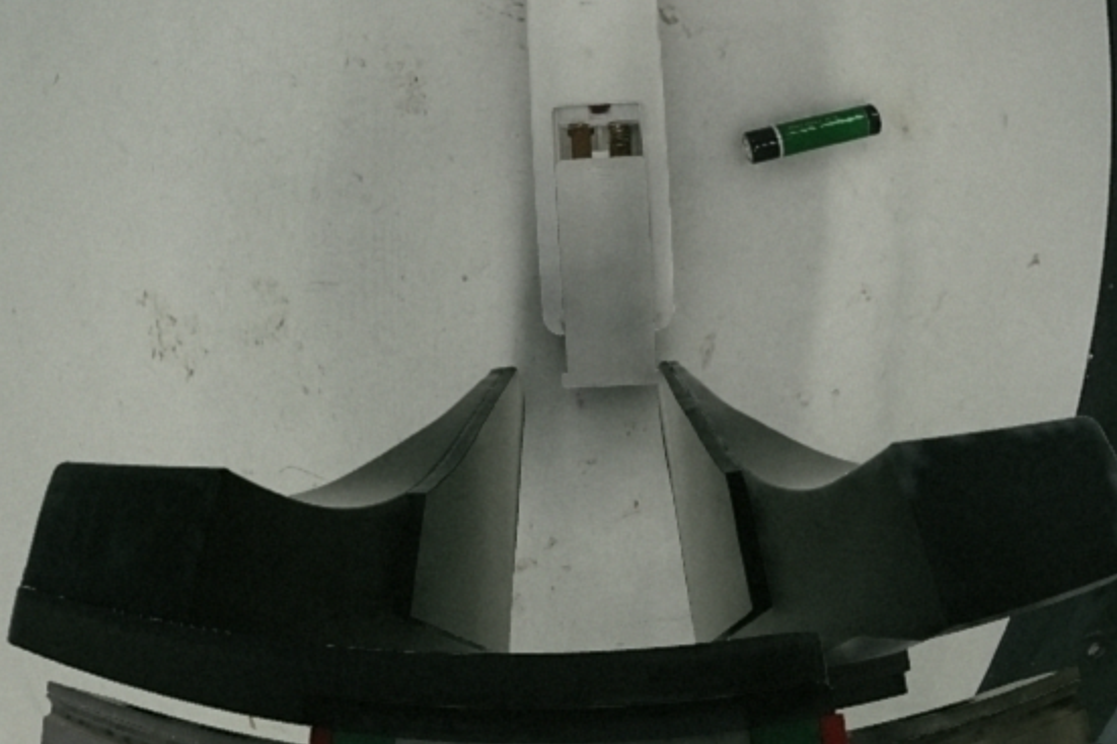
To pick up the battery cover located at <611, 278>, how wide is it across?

~2.3 centimetres

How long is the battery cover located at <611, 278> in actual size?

~6.3 centimetres

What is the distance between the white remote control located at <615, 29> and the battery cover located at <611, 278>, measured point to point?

~6.7 centimetres

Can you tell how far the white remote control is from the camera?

~14.8 centimetres

